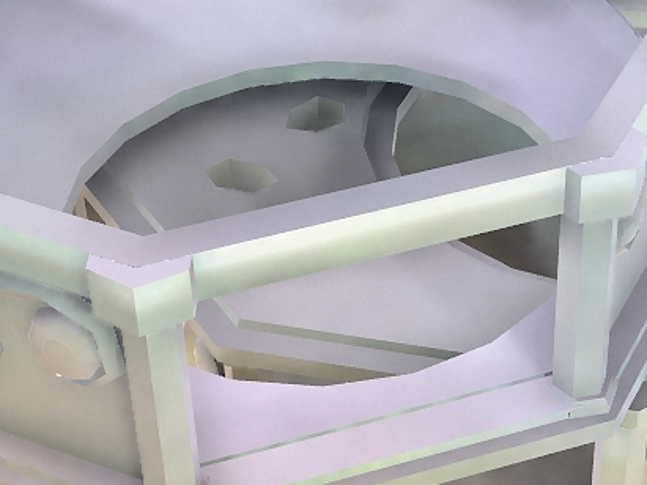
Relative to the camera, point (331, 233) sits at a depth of 17.0cm.
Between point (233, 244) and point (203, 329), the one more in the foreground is point (233, 244).
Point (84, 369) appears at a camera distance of 17.8cm.
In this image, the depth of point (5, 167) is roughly 22.9cm.
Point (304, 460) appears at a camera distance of 18.9cm.
